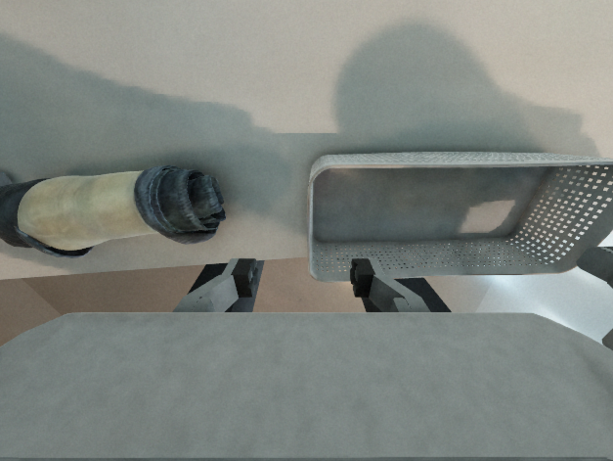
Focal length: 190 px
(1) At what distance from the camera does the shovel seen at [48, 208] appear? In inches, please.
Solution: 5.2
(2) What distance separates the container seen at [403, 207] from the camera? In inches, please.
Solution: 7.7
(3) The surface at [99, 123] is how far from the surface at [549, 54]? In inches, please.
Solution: 13.7
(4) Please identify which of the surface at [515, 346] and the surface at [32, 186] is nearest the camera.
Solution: surface at [515, 346]
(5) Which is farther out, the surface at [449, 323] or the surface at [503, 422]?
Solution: surface at [449, 323]
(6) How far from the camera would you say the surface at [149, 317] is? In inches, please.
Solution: 2.9
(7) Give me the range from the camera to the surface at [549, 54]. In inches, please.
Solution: 5.6
